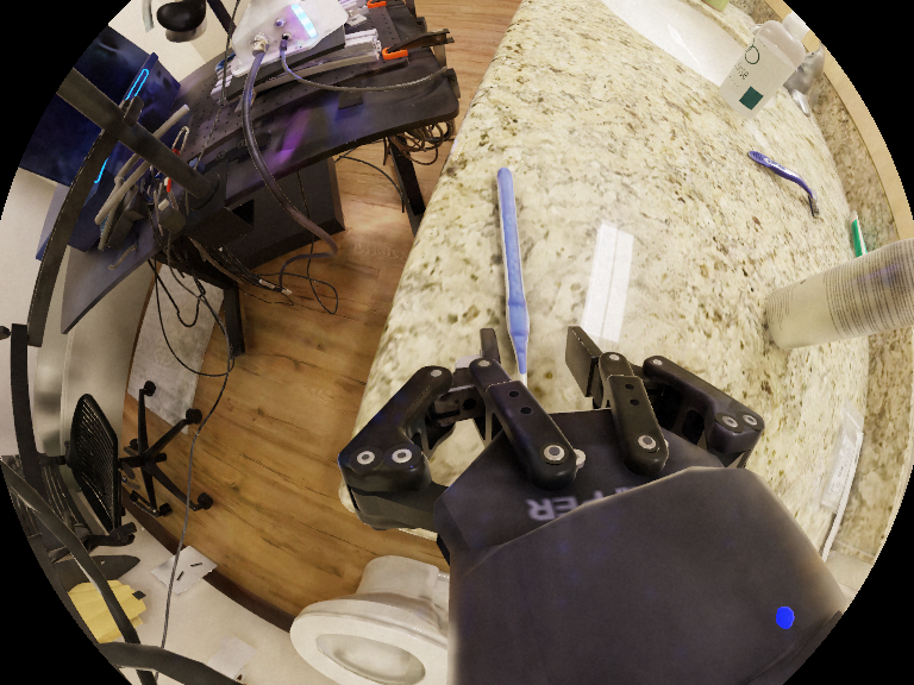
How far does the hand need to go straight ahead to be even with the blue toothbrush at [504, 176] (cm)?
about 6.2cm
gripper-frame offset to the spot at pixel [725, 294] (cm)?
16.4cm to the right, then 2.7cm up, then 3.2cm forward
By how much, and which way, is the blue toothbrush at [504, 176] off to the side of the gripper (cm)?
0.9cm to the left
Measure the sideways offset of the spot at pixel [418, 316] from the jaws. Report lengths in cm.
6.2cm to the left
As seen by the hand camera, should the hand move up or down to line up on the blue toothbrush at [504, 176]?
up
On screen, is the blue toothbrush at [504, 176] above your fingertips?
yes
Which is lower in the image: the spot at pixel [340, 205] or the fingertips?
the fingertips
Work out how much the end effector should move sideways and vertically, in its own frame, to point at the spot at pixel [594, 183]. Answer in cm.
5.9cm to the right, then 9.3cm up
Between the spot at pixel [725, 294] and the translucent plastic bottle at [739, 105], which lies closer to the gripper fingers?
the spot at pixel [725, 294]
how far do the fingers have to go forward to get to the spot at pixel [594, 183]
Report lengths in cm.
about 7.5cm
